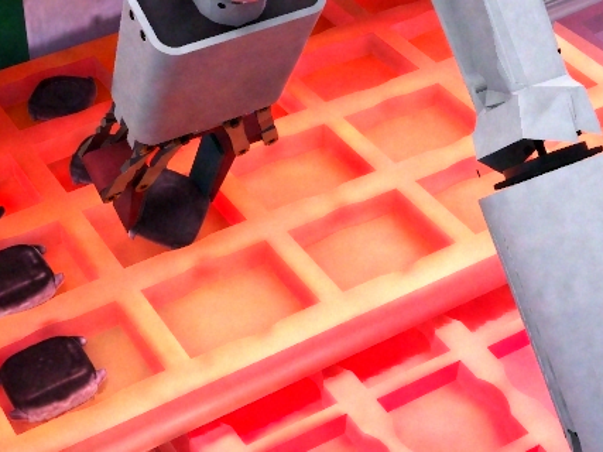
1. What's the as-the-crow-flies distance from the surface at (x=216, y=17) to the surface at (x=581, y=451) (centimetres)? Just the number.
23.4
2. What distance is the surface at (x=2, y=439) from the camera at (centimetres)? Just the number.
55.7
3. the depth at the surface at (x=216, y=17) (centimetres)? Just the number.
49.4
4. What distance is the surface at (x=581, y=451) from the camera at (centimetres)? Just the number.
39.4
